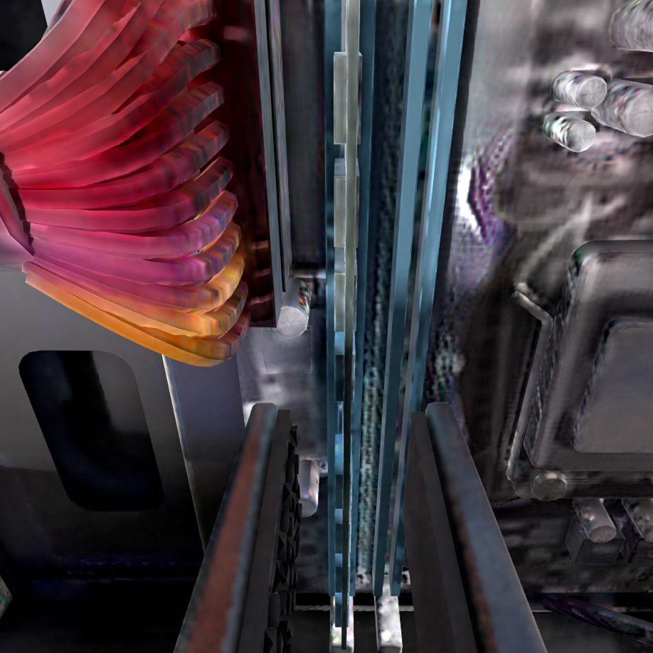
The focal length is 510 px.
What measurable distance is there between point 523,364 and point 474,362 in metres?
0.011

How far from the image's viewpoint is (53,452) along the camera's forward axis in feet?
0.520

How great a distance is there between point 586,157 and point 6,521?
170 millimetres

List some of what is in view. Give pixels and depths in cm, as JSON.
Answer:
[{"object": "memory stick", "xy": [345, 179], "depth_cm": 6.9}, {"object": "main power plug", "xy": [109, 87], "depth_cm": 3.9}]

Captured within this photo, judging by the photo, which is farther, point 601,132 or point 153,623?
point 153,623

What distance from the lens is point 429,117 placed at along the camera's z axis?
8.2 cm

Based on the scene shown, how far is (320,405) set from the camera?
0.111m

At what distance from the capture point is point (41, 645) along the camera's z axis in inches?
6.17

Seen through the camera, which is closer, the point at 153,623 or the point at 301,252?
the point at 301,252

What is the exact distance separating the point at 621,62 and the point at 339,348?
6.1cm

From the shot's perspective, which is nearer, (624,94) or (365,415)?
(624,94)

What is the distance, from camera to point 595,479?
4.64 inches

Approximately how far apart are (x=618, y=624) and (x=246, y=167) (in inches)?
6.00

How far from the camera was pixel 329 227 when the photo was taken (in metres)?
0.084

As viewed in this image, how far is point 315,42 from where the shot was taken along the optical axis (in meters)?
0.077

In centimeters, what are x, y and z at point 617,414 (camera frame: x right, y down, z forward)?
(5.9, 1.8, 10.2)

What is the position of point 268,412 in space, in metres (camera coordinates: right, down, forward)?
(-0.009, 0.013, 0.078)

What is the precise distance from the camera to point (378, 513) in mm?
122
